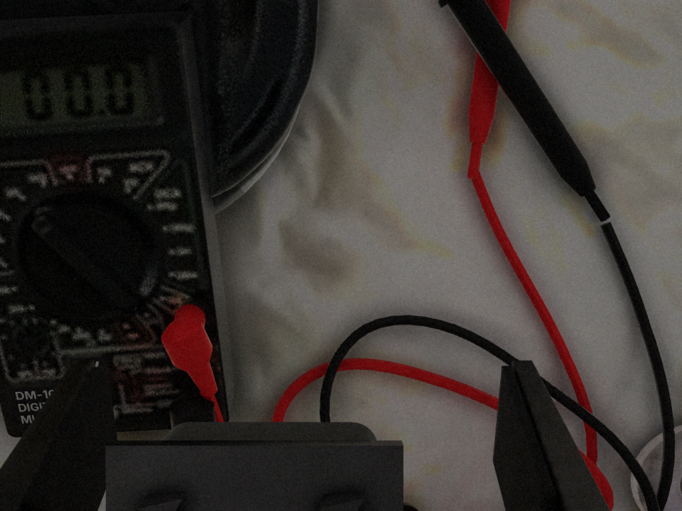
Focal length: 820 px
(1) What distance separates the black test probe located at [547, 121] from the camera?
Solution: 261 millimetres
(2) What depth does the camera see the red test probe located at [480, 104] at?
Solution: 268 millimetres
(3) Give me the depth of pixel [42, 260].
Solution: 228 millimetres
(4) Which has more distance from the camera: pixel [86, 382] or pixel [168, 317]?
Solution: pixel [168, 317]
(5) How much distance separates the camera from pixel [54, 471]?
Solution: 138 millimetres
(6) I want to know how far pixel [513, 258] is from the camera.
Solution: 270 millimetres
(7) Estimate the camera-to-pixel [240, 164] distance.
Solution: 238 millimetres
